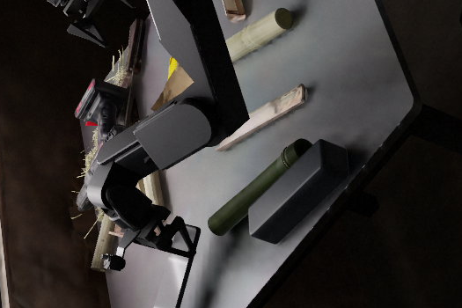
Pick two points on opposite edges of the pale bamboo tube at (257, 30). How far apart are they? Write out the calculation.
Real span ≈ 4.4 cm
Edges: (253, 22), (265, 43)
Apparent span = √((265 − 253)² + (43 − 22)²) = 24 px
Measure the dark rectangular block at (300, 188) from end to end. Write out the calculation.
Real span ≈ 21.7 cm
Edges: (252, 236), (344, 147)
Apparent span = √((344 − 252)² + (236 − 147)²) = 128 px
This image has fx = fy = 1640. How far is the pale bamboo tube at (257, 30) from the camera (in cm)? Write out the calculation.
Distance = focal length × real span ÷ apparent span = 1640 × 4.4 ÷ 24 = 300.7 cm
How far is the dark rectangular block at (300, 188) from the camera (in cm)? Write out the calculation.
Distance = focal length × real span ÷ apparent span = 1640 × 21.7 ÷ 128 = 278.0 cm
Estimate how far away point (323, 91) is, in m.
2.739
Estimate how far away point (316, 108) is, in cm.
274.1
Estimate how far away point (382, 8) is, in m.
2.685
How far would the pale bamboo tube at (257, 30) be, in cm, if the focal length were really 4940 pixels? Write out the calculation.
Distance = focal length × real span ÷ apparent span = 4940 × 4.4 ÷ 24 = 905.7 cm
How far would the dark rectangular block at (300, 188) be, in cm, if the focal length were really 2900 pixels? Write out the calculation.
Distance = focal length × real span ÷ apparent span = 2900 × 21.7 ÷ 128 = 491.6 cm
